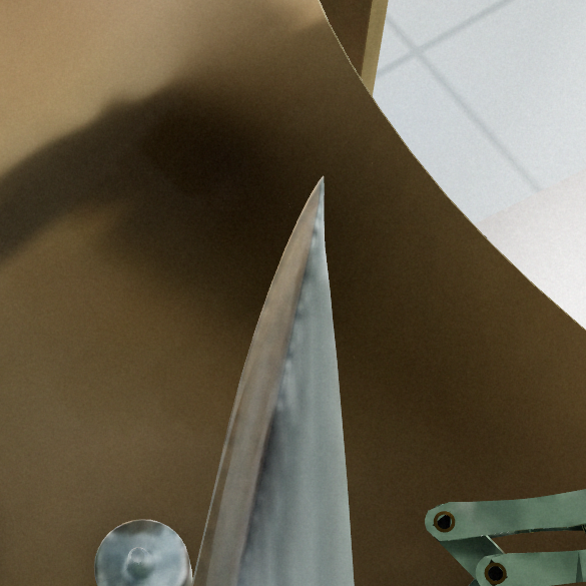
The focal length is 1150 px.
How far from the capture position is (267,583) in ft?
0.454

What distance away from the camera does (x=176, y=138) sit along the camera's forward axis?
0.505 meters

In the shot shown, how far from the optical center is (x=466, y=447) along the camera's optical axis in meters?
0.448

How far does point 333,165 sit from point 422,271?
62mm

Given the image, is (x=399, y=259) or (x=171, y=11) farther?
(x=171, y=11)

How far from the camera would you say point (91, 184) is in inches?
19.45

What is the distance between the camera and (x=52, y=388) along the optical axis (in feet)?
1.485

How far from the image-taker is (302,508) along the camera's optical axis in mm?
146

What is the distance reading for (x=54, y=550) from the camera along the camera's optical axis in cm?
42.4

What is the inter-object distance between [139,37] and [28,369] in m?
0.167

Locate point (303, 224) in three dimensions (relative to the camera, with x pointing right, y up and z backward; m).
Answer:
(0.002, 0.011, -0.194)

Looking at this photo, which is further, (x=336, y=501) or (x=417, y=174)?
(x=417, y=174)

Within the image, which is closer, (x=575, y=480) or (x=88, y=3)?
(x=575, y=480)

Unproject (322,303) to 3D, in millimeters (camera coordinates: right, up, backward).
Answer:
(4, -1, -168)

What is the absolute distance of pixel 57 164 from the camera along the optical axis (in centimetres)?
49.8

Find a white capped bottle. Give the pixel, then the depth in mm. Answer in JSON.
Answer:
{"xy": [128, 569], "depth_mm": 348}

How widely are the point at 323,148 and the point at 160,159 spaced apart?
0.070 m

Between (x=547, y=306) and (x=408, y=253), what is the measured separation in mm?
60
